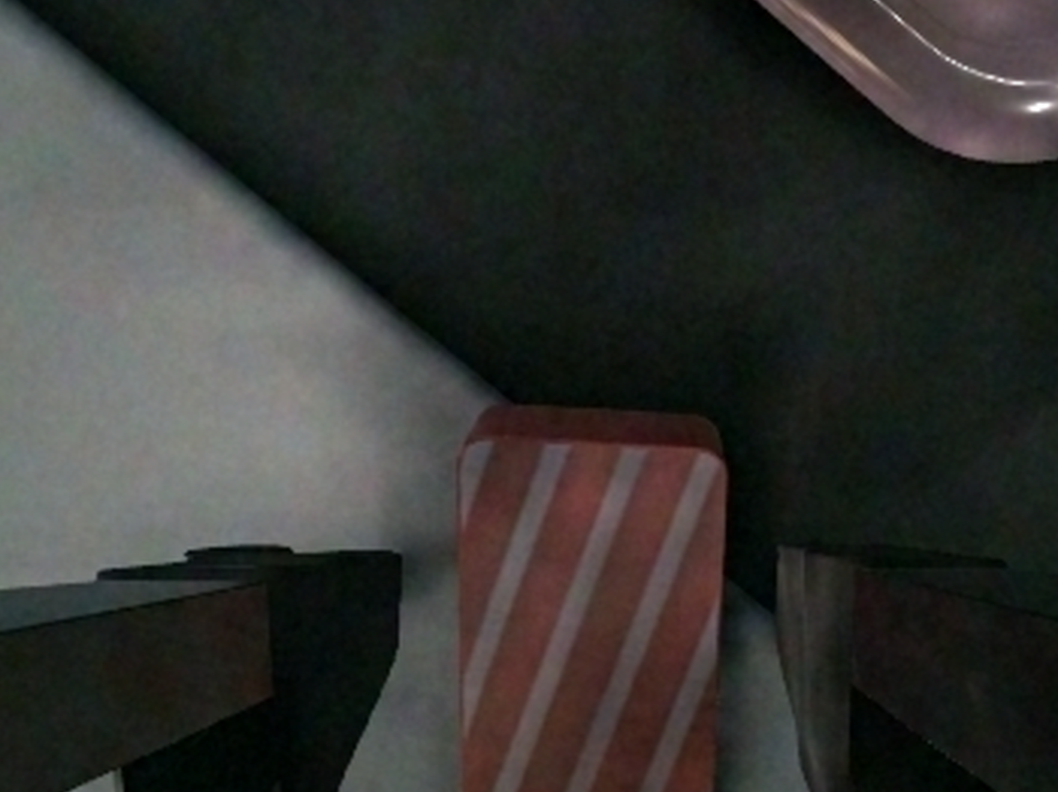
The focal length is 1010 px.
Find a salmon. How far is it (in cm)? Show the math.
Pixel: (584, 717)
Opposite edges: (459, 655), (718, 655)
Span in pixels = 718 - 459 = 259 px
Physical span ≈ 2.4 cm
Distance = focal length * physical span / span in pixels = 1010 * 2.4 / 259 = 9.4 cm
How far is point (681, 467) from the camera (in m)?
0.092
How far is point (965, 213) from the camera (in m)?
0.108
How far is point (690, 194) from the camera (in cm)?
10.7
